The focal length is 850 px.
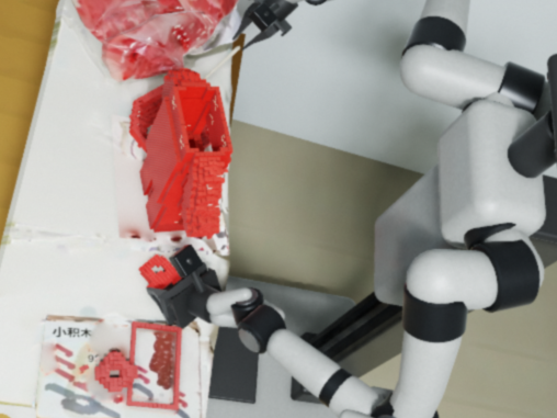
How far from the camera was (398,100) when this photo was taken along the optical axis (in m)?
2.469

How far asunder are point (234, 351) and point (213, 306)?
0.710 m

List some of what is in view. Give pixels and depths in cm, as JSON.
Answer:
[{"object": "white printed sheet", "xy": [61, 385], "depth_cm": 142.9}]

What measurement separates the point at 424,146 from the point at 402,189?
0.563ft

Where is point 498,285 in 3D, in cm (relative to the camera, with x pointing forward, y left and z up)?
(111.4, -29.1, -10.2)

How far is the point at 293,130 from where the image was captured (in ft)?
8.761

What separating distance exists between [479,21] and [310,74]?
50.4cm

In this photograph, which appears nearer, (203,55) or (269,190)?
(203,55)

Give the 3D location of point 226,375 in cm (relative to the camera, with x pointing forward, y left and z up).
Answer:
(209.0, 12.8, -40.9)

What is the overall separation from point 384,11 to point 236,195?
722 millimetres

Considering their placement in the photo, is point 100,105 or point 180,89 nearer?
point 180,89

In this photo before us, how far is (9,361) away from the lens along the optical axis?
1.424 m

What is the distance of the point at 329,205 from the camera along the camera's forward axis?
2.641 metres

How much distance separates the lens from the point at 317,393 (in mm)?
1326

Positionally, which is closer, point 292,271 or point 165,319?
point 165,319

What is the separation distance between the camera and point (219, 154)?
1.362m

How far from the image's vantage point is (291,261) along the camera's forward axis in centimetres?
251.3

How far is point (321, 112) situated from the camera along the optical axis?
2567 millimetres
